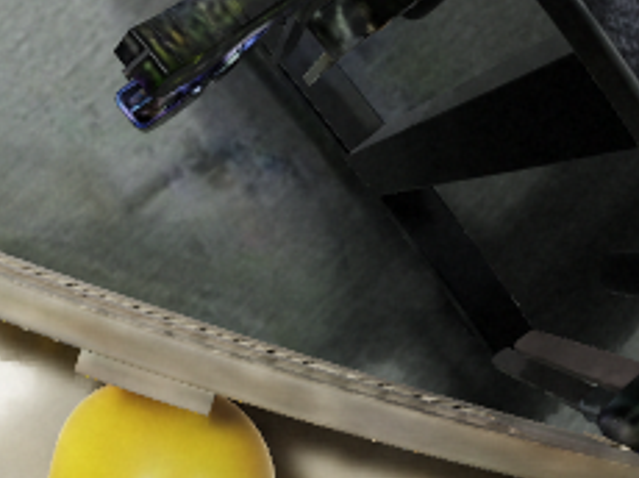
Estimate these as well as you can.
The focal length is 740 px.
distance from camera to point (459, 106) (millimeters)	505
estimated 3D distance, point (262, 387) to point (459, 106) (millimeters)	384
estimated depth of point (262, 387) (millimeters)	158
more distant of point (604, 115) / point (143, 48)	point (604, 115)
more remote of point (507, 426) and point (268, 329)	point (268, 329)
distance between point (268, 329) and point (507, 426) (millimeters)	771
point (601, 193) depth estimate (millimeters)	1040
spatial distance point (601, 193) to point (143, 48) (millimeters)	974
